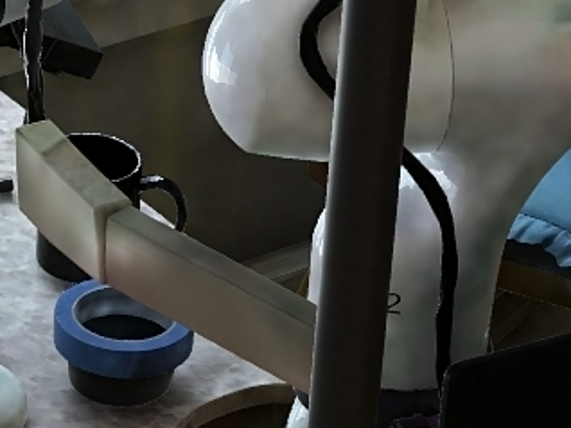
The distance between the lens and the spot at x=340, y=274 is 2.06m.
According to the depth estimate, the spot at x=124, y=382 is 3.27m from the camera.
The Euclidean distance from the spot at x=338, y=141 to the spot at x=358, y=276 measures 0.07m.
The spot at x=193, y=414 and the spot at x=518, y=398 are 1.10m apart.
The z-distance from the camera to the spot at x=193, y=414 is 3.30m.
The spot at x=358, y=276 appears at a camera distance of 2.06m.
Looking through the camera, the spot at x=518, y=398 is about 2.21m away.
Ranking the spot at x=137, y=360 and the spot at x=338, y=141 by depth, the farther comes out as the spot at x=137, y=360.
